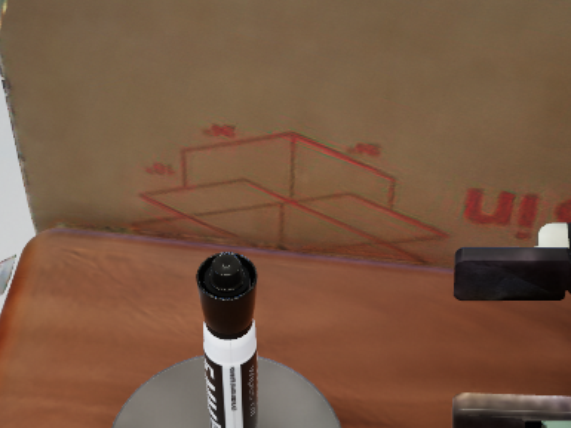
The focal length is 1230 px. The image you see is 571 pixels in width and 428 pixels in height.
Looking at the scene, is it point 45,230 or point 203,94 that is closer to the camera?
point 203,94

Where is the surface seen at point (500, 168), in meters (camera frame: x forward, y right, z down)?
(0.568, 0.099, -0.021)

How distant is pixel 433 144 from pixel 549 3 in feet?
0.308

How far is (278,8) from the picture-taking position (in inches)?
20.24

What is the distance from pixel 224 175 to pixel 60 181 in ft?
0.279

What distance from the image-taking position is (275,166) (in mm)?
586

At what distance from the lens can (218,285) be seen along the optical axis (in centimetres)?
36.5

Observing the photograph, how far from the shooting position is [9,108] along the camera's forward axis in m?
0.579

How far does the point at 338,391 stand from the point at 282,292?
62 mm

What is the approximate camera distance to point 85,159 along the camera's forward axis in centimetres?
59.8

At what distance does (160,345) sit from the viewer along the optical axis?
573 millimetres

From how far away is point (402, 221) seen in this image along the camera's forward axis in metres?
0.602

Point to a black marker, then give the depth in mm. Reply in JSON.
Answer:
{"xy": [239, 357], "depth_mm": 388}

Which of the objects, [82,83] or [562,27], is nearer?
[562,27]

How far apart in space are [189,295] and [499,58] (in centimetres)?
18.6

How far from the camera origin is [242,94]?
0.554m

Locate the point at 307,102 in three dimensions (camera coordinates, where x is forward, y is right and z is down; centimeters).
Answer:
(55.3, 1.0, -5.0)

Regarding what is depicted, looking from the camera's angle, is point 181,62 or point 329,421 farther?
point 181,62
